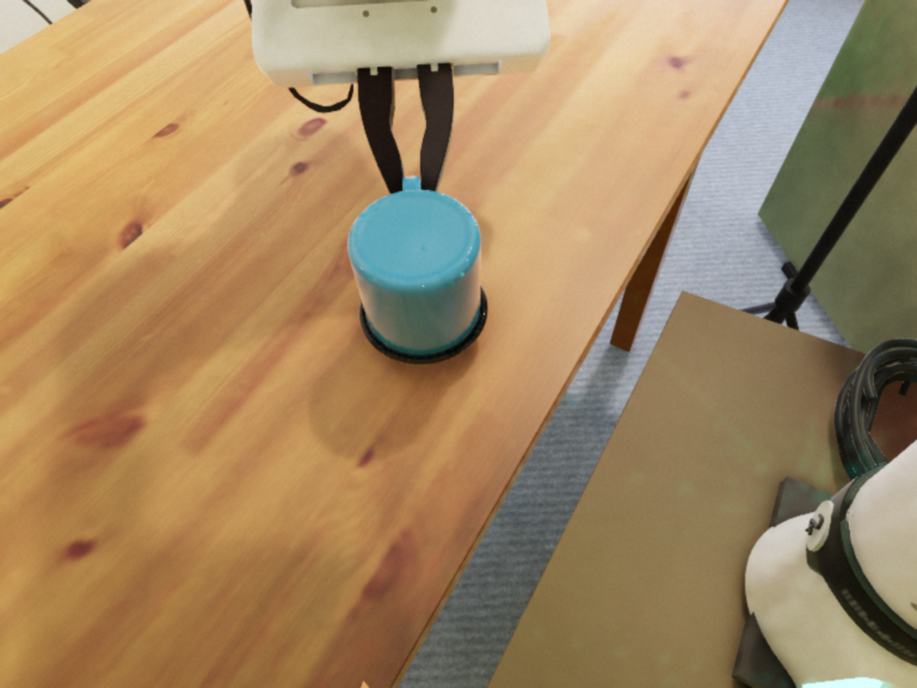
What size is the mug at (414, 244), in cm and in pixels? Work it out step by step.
True size ≈ 12.4 cm
Edges: (403, 179), (434, 362)
Size in pixels = √((434 − 403)² + (362 − 179)²) = 186 px
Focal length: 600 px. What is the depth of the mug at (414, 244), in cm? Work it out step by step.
Distance from the camera = focal length × true size / size in pixels = 600 × 12.4 / 186 = 40.0 cm
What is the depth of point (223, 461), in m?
0.394
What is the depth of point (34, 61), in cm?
67.3
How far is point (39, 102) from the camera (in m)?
0.629
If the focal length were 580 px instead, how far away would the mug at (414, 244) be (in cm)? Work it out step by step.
Distance from the camera = focal length × true size / size in pixels = 580 × 12.4 / 186 = 38.7 cm
